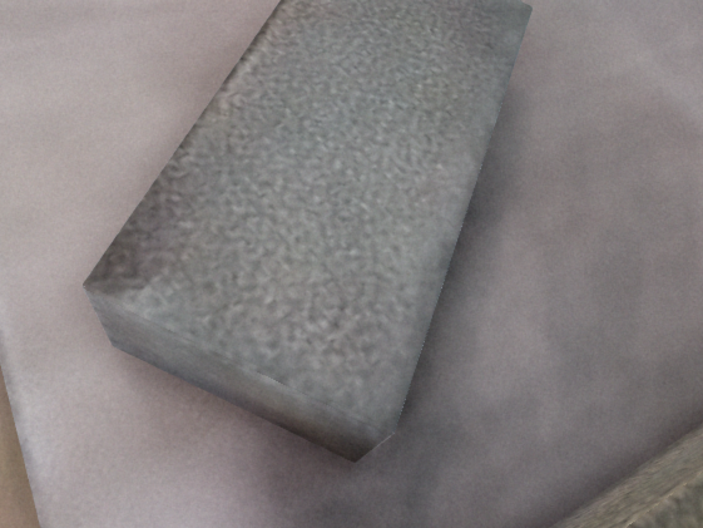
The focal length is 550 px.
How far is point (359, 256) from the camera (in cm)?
9.7
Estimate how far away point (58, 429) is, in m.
0.102
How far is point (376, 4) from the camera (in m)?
0.127
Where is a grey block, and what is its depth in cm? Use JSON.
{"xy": [355, 212], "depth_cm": 10.1}
